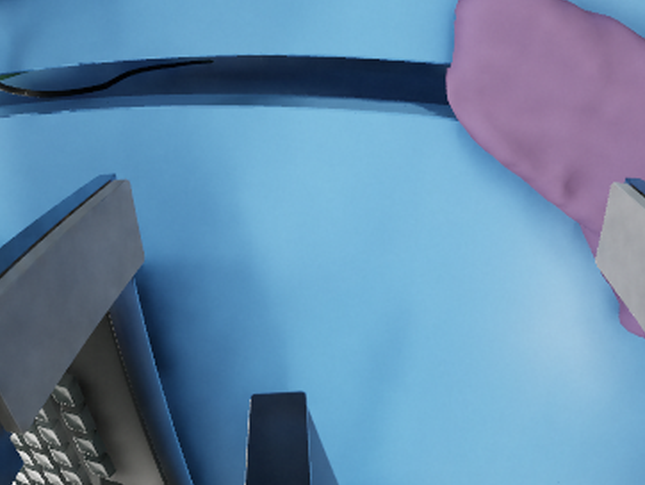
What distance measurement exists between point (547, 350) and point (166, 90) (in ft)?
0.772

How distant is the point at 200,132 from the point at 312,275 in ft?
0.232

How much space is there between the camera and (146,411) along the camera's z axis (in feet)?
0.722

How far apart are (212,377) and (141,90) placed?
6.39 inches

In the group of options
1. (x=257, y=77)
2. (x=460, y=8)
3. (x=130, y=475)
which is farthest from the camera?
(x=257, y=77)

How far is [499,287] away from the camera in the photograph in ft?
0.630

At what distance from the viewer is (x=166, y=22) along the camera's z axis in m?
0.164

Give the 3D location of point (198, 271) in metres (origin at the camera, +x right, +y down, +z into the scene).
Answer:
(-0.052, 0.012, 0.207)

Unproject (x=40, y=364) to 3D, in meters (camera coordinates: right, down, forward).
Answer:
(-0.039, 0.016, 0.061)

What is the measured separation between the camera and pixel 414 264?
193 mm

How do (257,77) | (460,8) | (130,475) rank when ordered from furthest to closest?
(257,77)
(130,475)
(460,8)

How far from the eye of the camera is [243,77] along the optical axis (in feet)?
0.966

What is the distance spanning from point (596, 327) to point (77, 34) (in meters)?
0.246

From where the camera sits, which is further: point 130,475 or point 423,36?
point 130,475

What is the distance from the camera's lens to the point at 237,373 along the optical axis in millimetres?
231

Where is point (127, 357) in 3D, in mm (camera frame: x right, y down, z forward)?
(-86, 48, 204)

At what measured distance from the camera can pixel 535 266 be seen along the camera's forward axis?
186mm

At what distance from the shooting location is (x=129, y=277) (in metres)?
0.090

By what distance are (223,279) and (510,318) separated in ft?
0.397

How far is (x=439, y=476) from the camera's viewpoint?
250mm

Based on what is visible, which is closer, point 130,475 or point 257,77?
point 130,475

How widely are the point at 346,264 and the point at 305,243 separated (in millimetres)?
18
